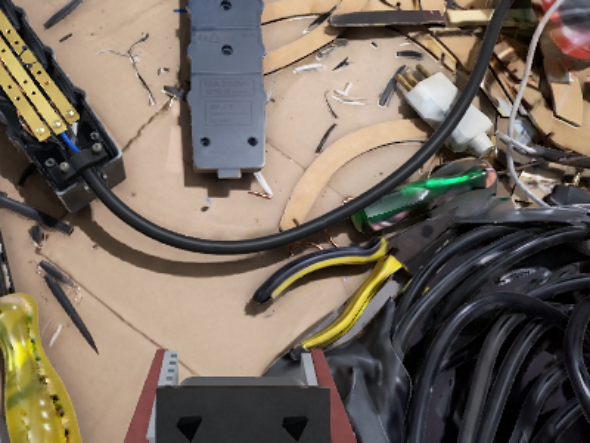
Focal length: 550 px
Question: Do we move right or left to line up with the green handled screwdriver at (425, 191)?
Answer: right

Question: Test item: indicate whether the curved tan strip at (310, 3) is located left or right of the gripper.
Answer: right

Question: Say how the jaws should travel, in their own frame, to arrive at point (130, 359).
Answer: left: 6.2 centimetres / down: 7.2 centimetres / forward: 11.9 centimetres

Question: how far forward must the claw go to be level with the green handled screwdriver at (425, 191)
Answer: ~17.6 centimetres

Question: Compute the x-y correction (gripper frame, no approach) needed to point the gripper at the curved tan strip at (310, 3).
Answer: right: 5.3 centimetres / up: 12.4 centimetres

